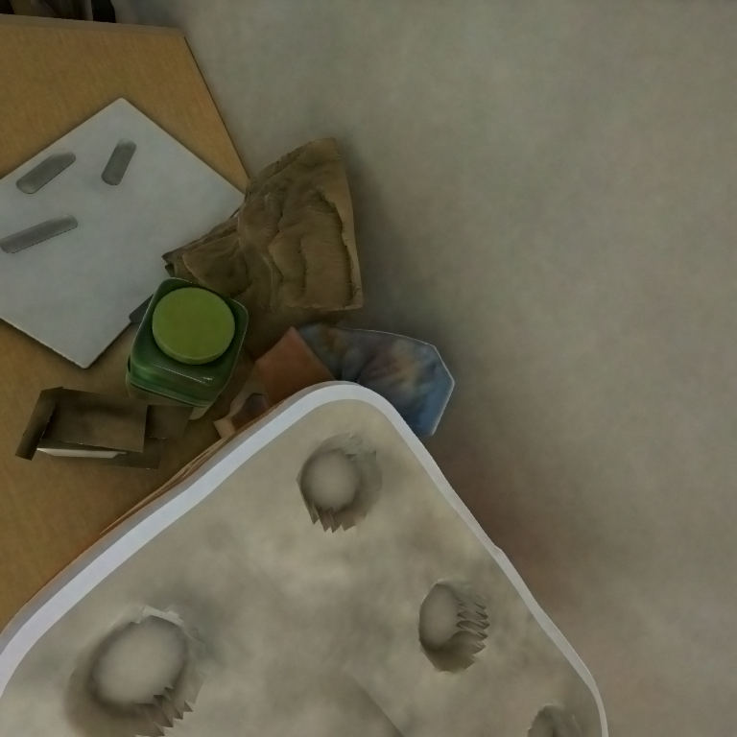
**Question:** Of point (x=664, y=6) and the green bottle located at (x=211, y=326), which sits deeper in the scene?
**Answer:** the green bottle located at (x=211, y=326)

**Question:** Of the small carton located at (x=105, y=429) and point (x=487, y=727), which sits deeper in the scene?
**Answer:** the small carton located at (x=105, y=429)

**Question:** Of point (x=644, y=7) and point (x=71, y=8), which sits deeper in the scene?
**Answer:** point (x=71, y=8)

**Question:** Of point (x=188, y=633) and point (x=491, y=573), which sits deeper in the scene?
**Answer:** point (x=491, y=573)

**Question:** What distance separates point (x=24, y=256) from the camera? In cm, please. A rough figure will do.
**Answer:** 43 cm

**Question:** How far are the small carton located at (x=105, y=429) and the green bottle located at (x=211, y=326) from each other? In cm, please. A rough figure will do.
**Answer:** 13 cm

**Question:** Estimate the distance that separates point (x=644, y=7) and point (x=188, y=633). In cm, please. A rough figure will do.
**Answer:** 35 cm

